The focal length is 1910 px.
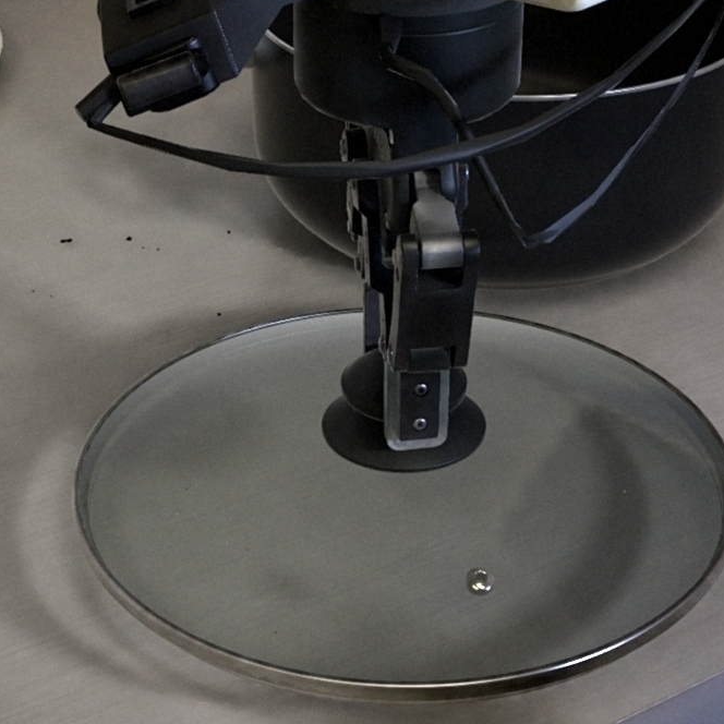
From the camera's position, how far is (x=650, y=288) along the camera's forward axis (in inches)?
34.96

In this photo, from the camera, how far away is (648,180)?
2.755 feet

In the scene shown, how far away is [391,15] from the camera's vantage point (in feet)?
1.91

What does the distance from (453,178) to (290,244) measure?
0.32 metres

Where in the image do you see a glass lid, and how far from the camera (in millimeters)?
[258,527], 663 millimeters

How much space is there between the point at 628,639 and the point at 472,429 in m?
0.10

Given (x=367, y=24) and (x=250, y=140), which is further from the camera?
(x=250, y=140)

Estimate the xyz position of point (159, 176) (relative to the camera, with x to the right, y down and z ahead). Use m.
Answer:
(-0.105, -0.096, 0.986)

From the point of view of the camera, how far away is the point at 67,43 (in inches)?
44.81

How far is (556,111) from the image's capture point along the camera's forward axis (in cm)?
56.0

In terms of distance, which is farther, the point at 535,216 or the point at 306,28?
the point at 535,216

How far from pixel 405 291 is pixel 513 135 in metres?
0.07

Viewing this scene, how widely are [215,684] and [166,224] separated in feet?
1.12

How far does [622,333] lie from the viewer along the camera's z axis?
85.3 centimetres

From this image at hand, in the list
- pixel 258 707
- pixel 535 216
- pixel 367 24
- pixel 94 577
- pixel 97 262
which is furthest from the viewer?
pixel 97 262

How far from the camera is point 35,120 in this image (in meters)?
1.04

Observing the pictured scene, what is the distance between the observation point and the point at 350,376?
69.1cm

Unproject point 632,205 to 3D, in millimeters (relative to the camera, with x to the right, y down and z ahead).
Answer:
(120, -69, 843)
